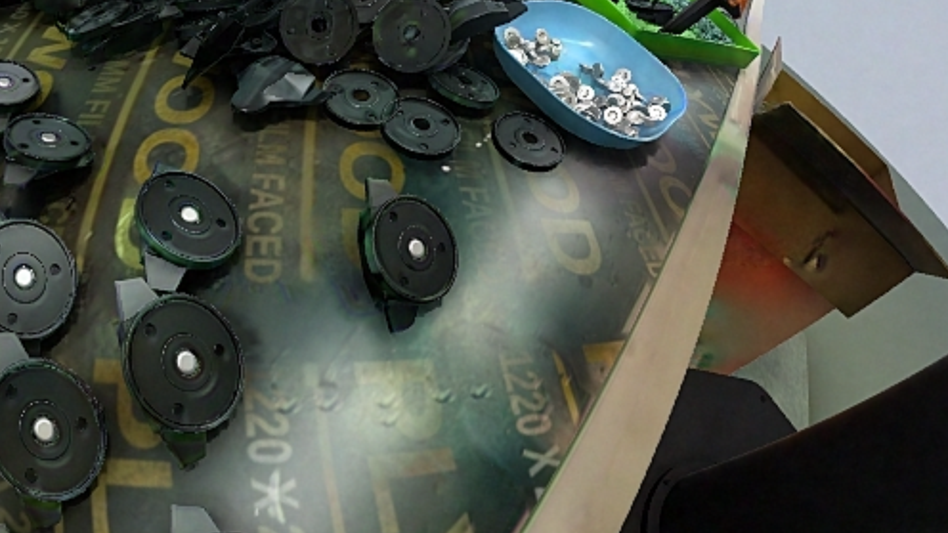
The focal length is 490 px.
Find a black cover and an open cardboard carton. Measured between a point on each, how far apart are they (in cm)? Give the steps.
Black cover: pixel (515, 121), depth ≈ 28.0 cm
Open cardboard carton: pixel (841, 243), depth ≈ 79.7 cm
Offset in the image plane ≈ 57.1 cm
Depth offset = 79.7 - 28.0 = 51.7 cm
Distance = √(offset in the image plane² + depth offset²) = √(57.1² + 51.7²) = 77.0 cm
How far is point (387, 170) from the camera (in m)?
0.223
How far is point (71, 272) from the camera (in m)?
0.118
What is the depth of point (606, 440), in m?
0.185
